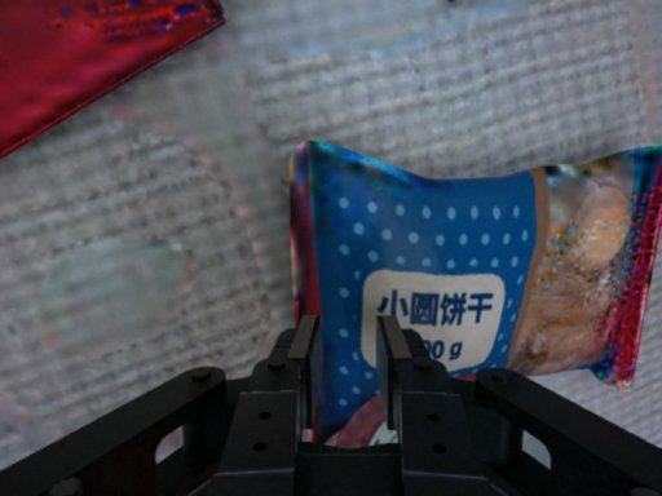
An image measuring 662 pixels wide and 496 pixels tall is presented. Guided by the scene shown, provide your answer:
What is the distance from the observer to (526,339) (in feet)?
0.664

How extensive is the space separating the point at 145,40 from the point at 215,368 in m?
0.113

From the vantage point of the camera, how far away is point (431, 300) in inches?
6.75

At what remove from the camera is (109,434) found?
0.085 meters

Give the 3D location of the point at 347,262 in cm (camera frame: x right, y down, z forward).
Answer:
(0.6, 0.6, 16.9)

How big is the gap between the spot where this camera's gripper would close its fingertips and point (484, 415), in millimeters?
58

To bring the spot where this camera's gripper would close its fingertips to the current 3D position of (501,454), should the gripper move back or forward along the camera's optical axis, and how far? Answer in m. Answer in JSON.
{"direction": "back", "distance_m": 0.049}

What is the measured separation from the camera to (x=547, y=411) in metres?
0.090

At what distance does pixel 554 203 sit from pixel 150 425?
17.1 cm

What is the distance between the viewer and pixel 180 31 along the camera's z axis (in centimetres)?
15.0

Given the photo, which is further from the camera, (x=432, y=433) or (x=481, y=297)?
(x=481, y=297)

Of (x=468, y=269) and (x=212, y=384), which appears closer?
(x=212, y=384)

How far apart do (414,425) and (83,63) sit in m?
0.150

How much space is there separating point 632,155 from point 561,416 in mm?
159

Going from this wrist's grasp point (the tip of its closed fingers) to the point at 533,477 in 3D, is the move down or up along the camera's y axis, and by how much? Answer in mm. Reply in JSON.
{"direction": "down", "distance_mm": 17}

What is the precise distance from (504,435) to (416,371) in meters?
0.024

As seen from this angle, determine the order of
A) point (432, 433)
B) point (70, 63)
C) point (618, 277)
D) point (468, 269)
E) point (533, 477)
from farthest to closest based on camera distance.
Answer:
point (618, 277)
point (468, 269)
point (70, 63)
point (533, 477)
point (432, 433)

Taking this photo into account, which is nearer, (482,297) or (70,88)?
(70,88)

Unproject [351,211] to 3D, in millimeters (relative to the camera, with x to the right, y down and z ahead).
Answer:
(8, -14, 165)

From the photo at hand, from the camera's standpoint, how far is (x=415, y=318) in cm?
17.4

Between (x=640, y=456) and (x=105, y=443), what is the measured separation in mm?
98

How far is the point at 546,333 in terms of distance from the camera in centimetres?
20.2

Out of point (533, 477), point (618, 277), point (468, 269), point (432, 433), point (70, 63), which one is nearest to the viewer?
point (432, 433)

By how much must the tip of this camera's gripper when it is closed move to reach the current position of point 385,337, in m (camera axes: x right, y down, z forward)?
(0.010, -0.008, -0.019)

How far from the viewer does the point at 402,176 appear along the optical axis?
0.545 ft

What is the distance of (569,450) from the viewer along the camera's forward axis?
8.2 cm

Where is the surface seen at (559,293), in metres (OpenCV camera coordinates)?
(0.104, 0.021, 0.197)
